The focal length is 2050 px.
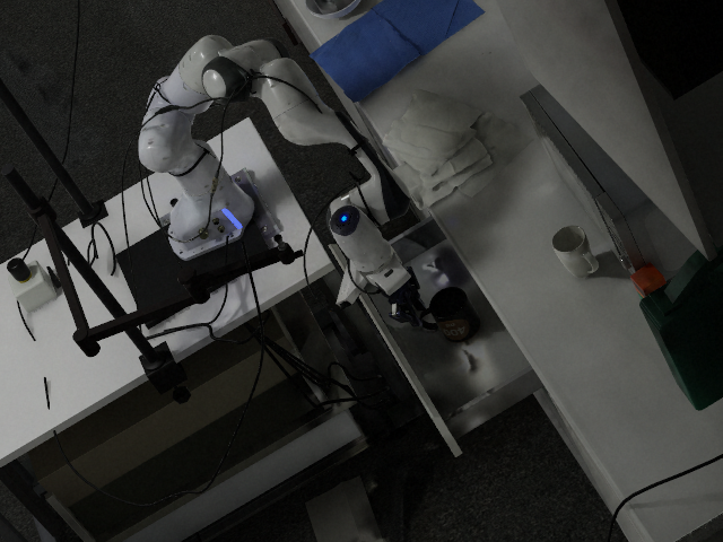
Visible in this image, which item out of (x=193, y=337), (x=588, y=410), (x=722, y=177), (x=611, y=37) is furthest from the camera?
(x=193, y=337)

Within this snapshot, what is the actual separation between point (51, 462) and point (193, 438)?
1.143 ft

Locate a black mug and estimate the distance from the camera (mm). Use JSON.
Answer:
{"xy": [454, 302], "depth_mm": 4457}

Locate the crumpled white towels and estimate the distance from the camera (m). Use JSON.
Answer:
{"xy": [433, 127], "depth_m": 4.617}

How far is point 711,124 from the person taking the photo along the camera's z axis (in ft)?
11.202

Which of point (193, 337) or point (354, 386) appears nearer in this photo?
point (193, 337)

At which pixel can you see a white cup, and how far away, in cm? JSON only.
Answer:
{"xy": [578, 263], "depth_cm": 416.0}

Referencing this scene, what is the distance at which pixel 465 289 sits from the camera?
4.578m

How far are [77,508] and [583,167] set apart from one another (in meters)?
1.674

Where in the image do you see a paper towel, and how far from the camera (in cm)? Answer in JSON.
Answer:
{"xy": [490, 136], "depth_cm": 454.7}

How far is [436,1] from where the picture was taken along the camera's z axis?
4.895 meters

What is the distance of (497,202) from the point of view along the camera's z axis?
14.525 ft

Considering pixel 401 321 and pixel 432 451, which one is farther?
pixel 432 451

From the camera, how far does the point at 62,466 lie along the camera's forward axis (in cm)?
488.4

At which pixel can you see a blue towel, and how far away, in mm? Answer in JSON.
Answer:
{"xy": [427, 26], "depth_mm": 4853}

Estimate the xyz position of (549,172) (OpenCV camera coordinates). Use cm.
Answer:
(40.6, -21.4, 442.5)

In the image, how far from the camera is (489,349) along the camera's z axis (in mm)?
4447

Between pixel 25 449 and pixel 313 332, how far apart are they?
87.0 cm

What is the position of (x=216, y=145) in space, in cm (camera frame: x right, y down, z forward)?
(-36.3, -31.5, 511.7)

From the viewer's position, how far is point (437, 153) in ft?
14.974

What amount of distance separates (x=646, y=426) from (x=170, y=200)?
158.9 cm

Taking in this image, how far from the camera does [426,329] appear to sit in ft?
14.929
